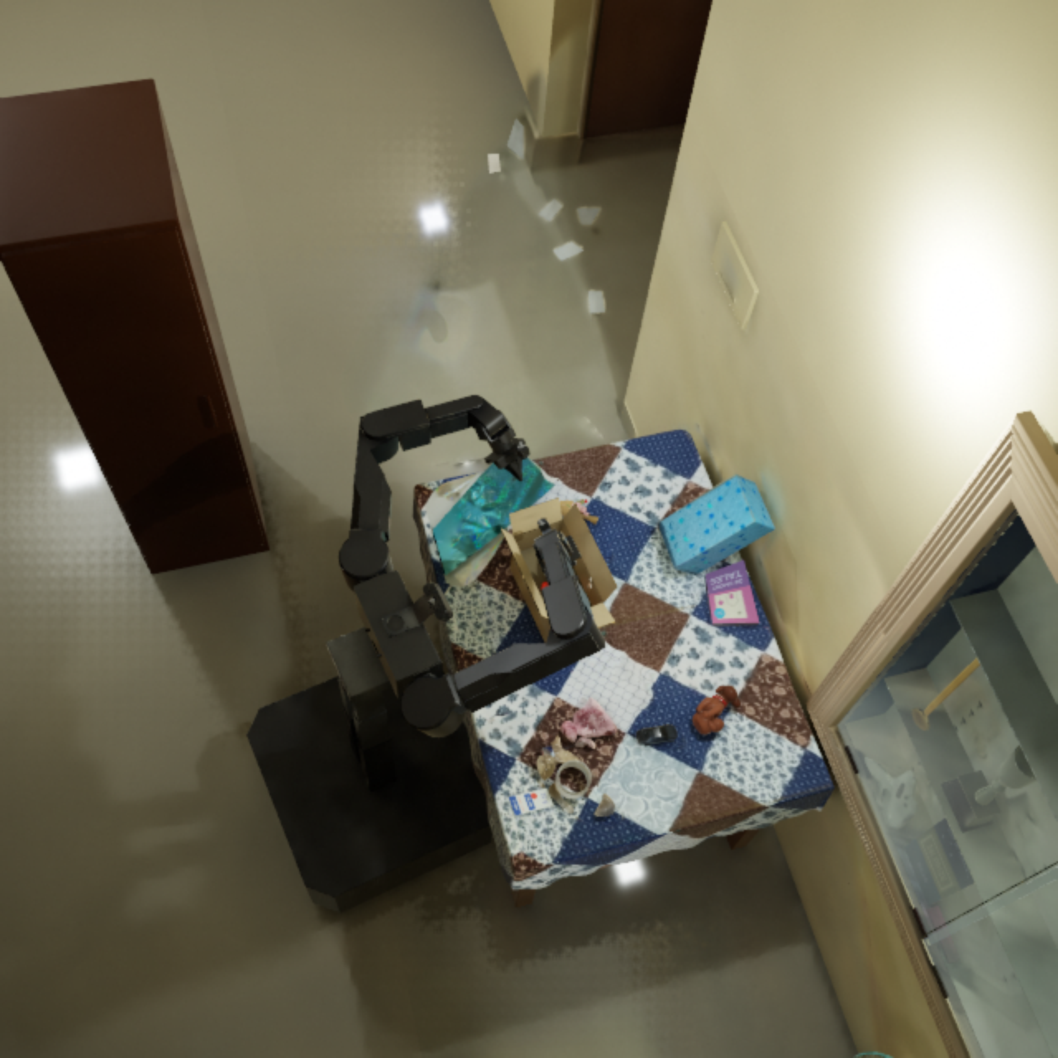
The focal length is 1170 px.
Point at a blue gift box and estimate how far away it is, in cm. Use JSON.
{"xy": [726, 529], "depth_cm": 309.0}
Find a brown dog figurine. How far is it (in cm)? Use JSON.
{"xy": [705, 716], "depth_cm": 297.2}
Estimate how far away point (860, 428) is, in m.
2.557
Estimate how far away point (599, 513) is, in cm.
333.3
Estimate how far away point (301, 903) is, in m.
3.442
